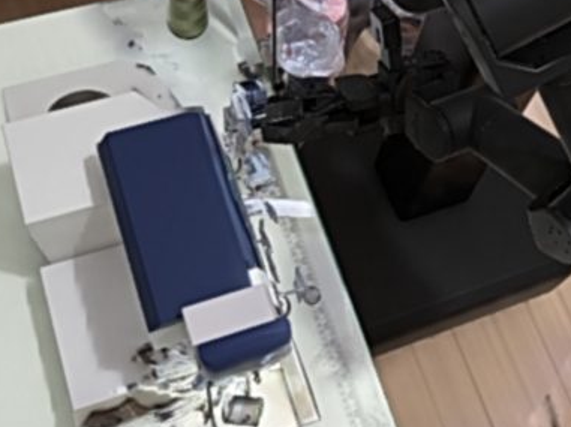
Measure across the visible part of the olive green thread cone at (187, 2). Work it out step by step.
Real span ≈ 6.0 cm
Edges: (166, 2), (206, 2)
Apparent span = 206 - 166 = 40 px
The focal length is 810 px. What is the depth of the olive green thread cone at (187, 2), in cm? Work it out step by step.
Depth = focal length · real span / apparent span = 810 · 6.0 / 40 = 121.5 cm
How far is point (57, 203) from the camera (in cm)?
92.1
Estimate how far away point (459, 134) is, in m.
1.02
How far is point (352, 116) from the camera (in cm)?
106.4
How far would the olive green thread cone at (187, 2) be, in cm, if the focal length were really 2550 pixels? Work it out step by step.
Depth = focal length · real span / apparent span = 2550 · 6.0 / 40 = 382.5 cm
